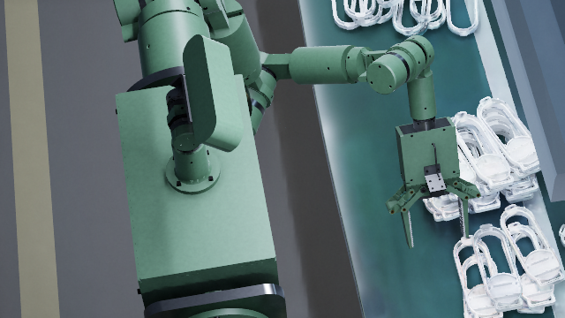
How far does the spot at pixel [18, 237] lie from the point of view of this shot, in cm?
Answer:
Approx. 373 cm.
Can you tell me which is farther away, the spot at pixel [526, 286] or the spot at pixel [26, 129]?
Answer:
The spot at pixel [26, 129].
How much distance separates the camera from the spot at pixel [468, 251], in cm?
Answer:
Approx. 277 cm.
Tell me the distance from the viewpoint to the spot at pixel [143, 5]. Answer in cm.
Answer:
Approx. 226 cm.
